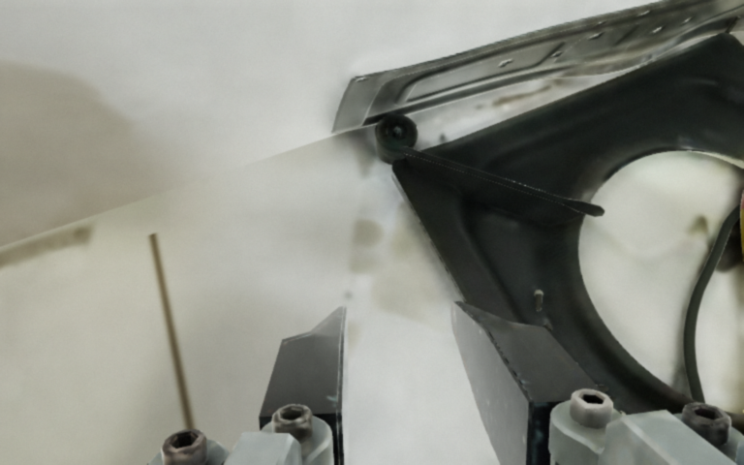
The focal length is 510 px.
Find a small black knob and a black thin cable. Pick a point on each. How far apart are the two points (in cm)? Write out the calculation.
Small black knob: pixel (402, 126), depth ≈ 24.0 cm
Black thin cable: pixel (700, 285), depth ≈ 22.7 cm
Gap in the image plane ≈ 15.0 cm
Depth gap = 24.0 - 22.7 = 1.3 cm
Straight-line distance = √(gap in the image plane² + depth gap²) = √(15.0² + 1.3²) = 15.1 cm
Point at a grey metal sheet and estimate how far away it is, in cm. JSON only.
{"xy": [628, 47], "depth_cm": 25.6}
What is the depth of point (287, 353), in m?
0.09
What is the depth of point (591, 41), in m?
0.23
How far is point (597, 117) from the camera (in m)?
0.26
